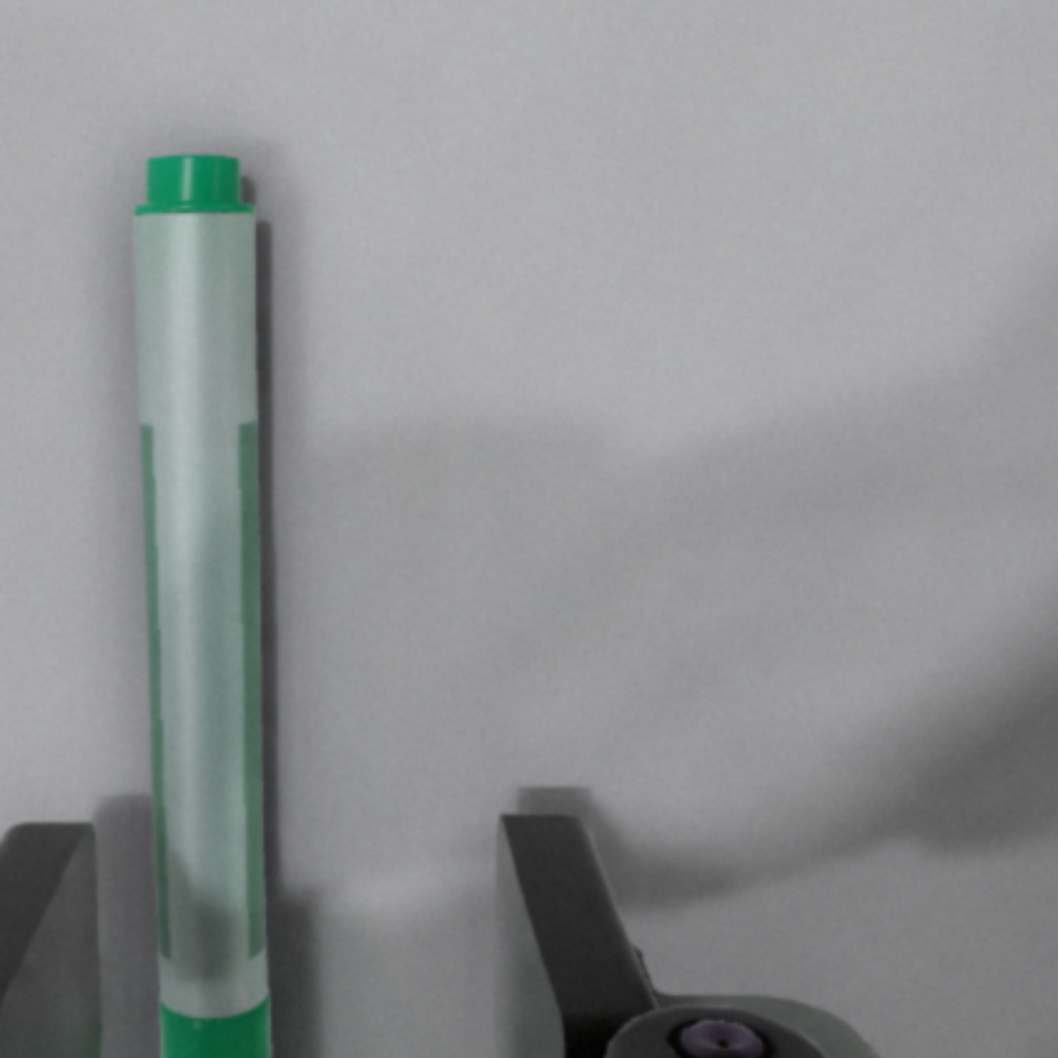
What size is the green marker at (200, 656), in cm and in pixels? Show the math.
True size ≈ 7.5 cm
Edges: (192, 155), (207, 1017)
Apparent size = √((207 − 192)² + (1017 − 155)²) = 862 px
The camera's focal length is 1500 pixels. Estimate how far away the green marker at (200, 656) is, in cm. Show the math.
Depth = focal length × true size ÷ apparent size = 1500 × 7.5 ÷ 862 = 13.1 cm
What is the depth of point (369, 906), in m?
0.144
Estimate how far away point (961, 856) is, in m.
0.143
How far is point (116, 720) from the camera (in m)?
0.140
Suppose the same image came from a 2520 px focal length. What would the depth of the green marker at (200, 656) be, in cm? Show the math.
Depth = focal length × true size ÷ apparent size = 2520 × 7.5 ÷ 862 = 21.9 cm
